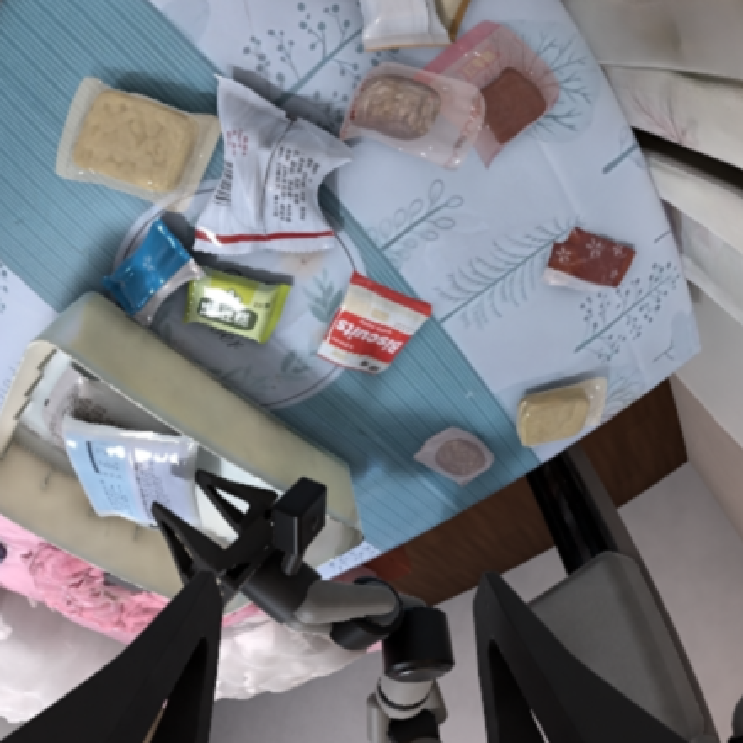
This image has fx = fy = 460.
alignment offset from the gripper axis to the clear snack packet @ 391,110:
right 2.6 cm, up 11.6 cm
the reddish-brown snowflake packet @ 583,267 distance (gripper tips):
34.4 cm
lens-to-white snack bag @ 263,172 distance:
24.5 cm
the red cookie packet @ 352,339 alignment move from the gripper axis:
right 0.2 cm, down 6.1 cm
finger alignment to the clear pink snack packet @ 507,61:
right 10.5 cm, up 15.8 cm
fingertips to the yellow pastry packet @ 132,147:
left 13.9 cm, up 10.2 cm, forward 22.1 cm
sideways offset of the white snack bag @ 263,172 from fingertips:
left 5.0 cm
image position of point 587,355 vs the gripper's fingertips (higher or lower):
higher
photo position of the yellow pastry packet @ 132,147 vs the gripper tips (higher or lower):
higher
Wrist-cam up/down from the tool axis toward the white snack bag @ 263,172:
up
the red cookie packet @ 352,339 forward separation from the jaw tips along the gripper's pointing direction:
28.0 cm
